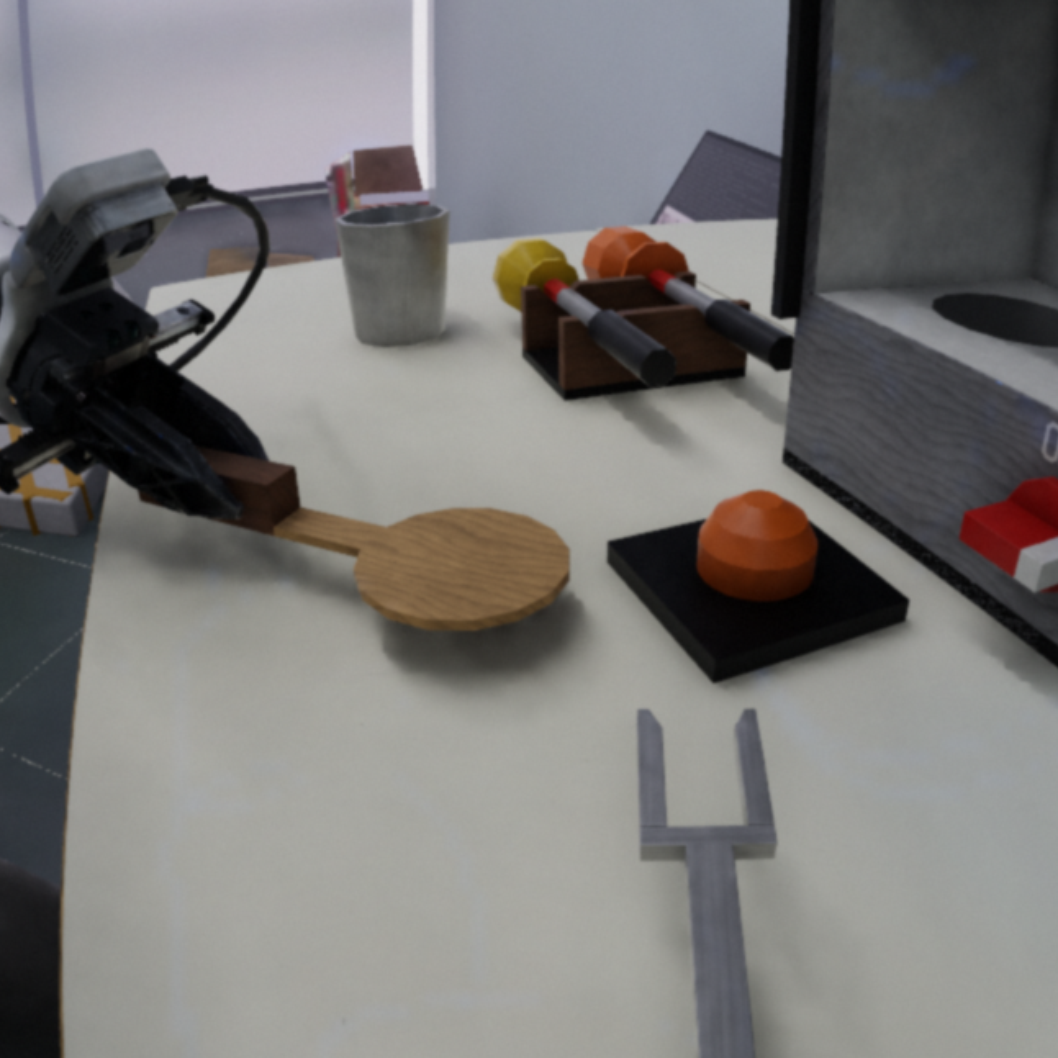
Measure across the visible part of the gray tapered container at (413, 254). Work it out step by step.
True size ~ 6.1 cm
Opposite edges: (345, 279), (447, 271)
Size in pixels = sqrt((447 - 345)**2 + (279 - 271)**2) = 102 px
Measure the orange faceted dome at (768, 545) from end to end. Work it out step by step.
True size ~ 3.9 cm
Opposite edges: (697, 541), (816, 549)
Size in pixels = sqrt((816 - 697)**2 + (549 - 541)**2) = 119 px
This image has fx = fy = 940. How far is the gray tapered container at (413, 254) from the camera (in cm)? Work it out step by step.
Depth = focal length * true size / size in pixels = 940 * 6.1 / 102 = 56.2 cm
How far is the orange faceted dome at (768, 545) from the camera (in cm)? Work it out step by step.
Depth = focal length * true size / size in pixels = 940 * 3.9 / 119 = 30.8 cm
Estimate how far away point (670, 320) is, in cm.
47.0
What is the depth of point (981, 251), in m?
0.393
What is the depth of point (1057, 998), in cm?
18.1
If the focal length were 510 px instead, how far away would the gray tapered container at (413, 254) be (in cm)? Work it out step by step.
Depth = focal length * true size / size in pixels = 510 * 6.1 / 102 = 30.5 cm
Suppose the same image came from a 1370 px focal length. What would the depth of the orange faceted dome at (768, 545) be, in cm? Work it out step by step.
Depth = focal length * true size / size in pixels = 1370 * 3.9 / 119 = 44.9 cm
